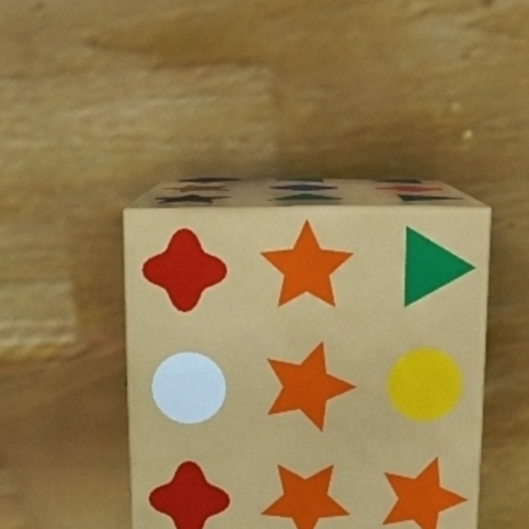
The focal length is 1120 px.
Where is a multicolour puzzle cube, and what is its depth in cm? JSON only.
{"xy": [240, 406], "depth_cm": 17.6}
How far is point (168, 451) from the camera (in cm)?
17.8
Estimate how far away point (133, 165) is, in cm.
22.5
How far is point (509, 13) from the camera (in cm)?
22.0
